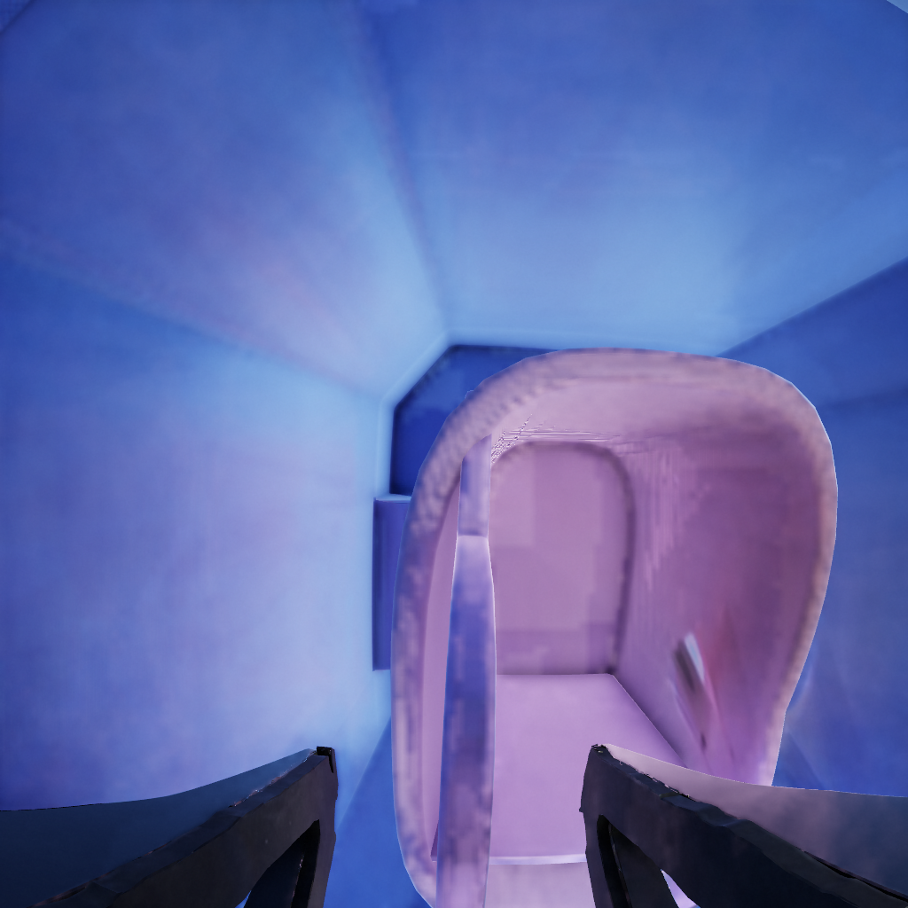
The distance separating the spot at pixel (x=347, y=217) from the fingertips is 11.8 centimeters.
Relative to the gripper, the spot at pixel (x=538, y=555) is on the right.
The side of the gripper that the spot at pixel (x=865, y=422) is on is the right.
The axial distance from the jaws to the spot at pixel (x=538, y=555) is 18.7 centimeters.
Relative to the camera, the spot at pixel (x=865, y=422) sits at a depth of 16.3 centimeters.
In the gripper's camera frame, the direction toward the spot at pixel (x=865, y=422) is up.
